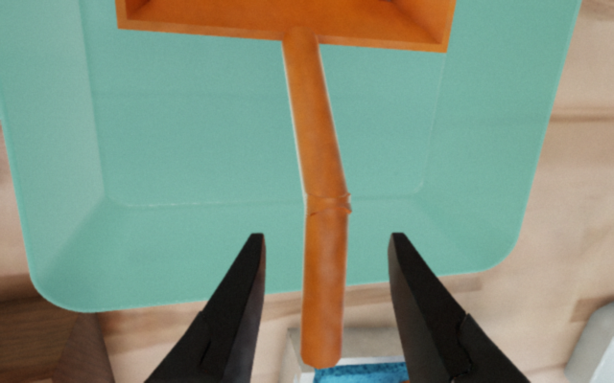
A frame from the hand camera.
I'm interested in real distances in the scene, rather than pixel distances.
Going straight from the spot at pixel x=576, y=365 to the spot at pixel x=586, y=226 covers 12.9 centimeters.
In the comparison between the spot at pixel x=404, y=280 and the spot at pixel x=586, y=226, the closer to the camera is the spot at pixel x=404, y=280.
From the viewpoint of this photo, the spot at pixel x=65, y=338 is 16.4 centimeters away.
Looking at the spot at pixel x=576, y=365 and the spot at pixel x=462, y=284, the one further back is the spot at pixel x=576, y=365.
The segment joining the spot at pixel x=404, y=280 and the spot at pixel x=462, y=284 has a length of 18.0 centimeters.
